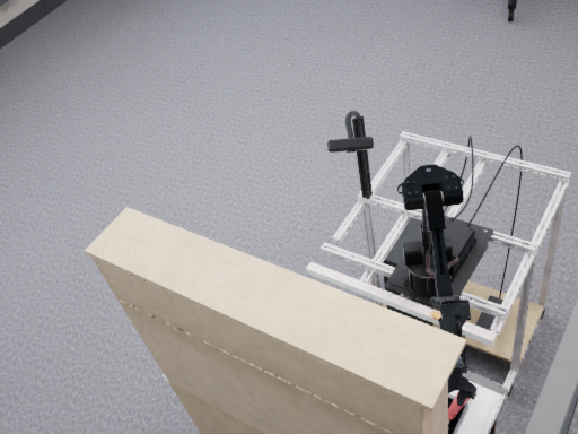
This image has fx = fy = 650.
Q1. At what distance from the camera does the point at (484, 345) appear?
a) 9 feet b) 6 feet
A1. b

Q2. Which is at a greater distance from the camera, the point at (61, 388) or the point at (301, 142)?
a) the point at (61, 388) b) the point at (301, 142)
A2. b

Q3. Tell me: the point at (212, 196) or the point at (29, 398), which is nearer the camera?
a) the point at (29, 398) b) the point at (212, 196)
A3. a

Q4. camera to the point at (141, 235) distance pls
a) 4 feet b) 2 feet c) 1 foot
A4. a

